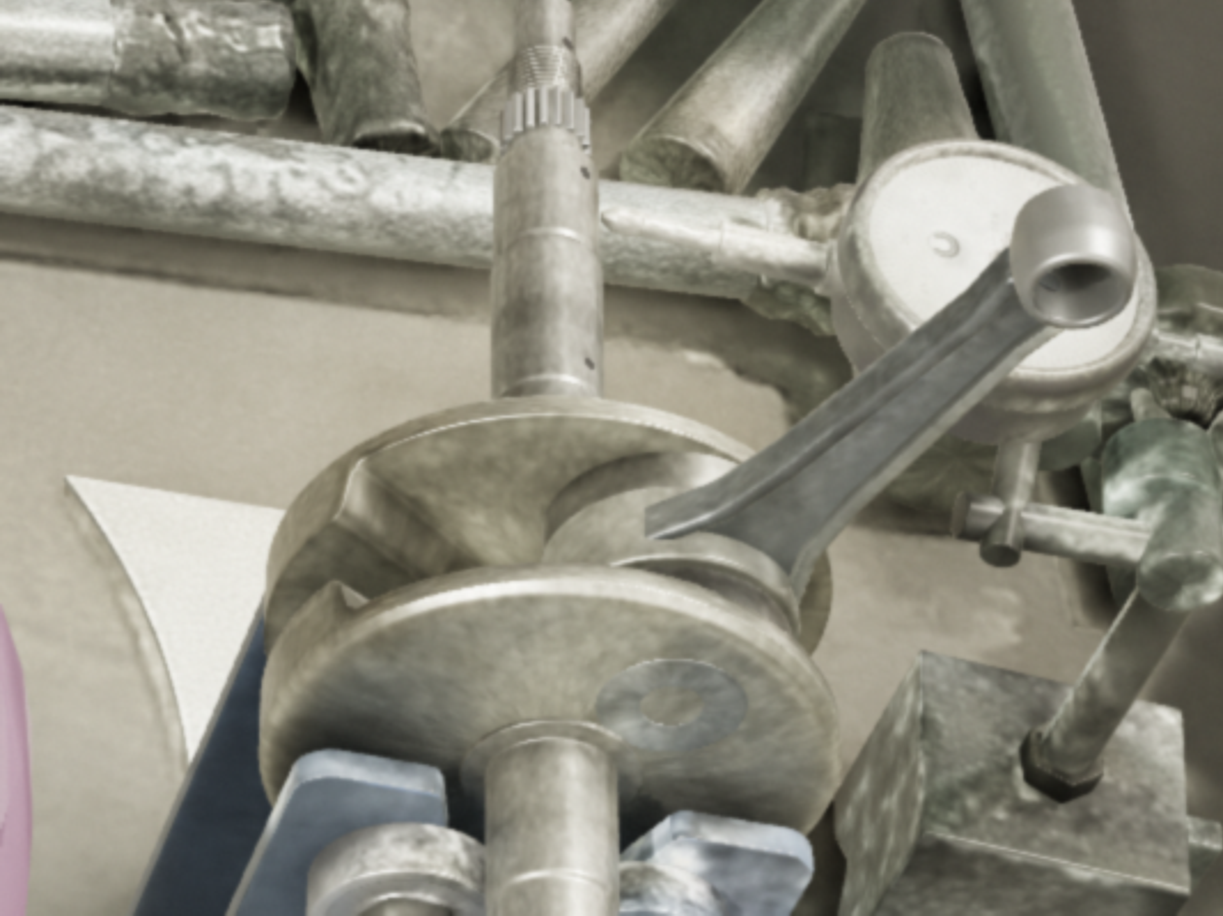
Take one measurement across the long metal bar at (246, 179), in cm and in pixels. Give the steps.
Physical size ≈ 2.3 cm
Edge pixels: (240, 238), (252, 135)
Size in the image = √((252 − 240)² + (238 − 135)²) = 104 px
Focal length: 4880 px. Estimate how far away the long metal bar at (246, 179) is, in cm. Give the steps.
Distance = focal length × physical size ÷ size in the image = 4880 × 2.3 ÷ 104 = 107.9 cm
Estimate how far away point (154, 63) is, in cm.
111.1
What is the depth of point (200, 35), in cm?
111.6
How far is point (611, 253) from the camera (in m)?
1.12
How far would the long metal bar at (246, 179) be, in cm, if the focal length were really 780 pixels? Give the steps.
Distance = focal length × physical size ÷ size in the image = 780 × 2.3 ÷ 104 = 17.2 cm
